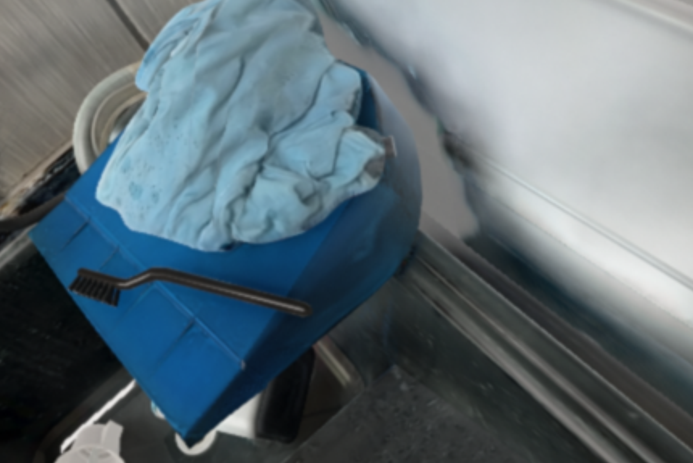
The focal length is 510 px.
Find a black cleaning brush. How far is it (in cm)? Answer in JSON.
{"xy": [94, 291], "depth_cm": 31.8}
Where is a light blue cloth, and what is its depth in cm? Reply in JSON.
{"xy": [203, 158], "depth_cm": 27.2}
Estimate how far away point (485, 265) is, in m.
0.513
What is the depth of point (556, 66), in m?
0.241
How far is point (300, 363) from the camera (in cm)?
54.6
